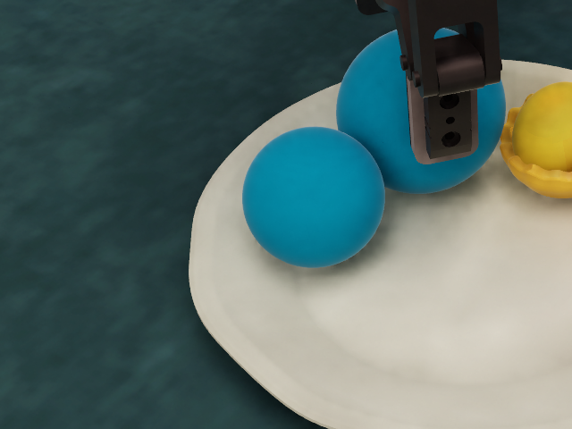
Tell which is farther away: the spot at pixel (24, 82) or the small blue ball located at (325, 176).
The spot at pixel (24, 82)
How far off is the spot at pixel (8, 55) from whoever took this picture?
64.8 cm
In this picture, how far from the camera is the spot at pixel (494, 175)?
54.9 cm
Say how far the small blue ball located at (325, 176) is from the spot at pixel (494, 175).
8.9 cm
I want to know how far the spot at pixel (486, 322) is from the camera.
49.4 cm
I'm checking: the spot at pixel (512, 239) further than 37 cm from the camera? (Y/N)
Y
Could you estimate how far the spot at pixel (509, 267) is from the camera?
51.2 cm
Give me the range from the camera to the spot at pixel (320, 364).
47.8 cm
